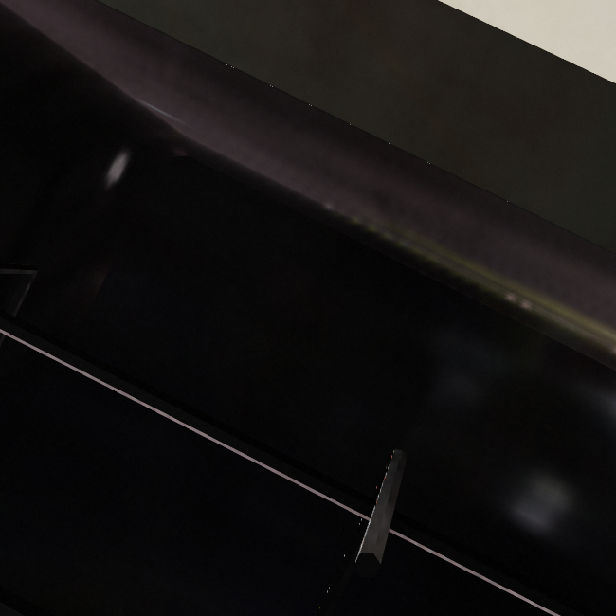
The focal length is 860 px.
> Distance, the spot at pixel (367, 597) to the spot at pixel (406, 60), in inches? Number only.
9
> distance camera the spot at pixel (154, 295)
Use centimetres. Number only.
31
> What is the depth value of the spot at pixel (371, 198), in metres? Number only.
0.20
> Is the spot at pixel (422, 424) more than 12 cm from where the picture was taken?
Yes.
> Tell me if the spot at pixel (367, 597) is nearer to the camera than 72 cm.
Yes.
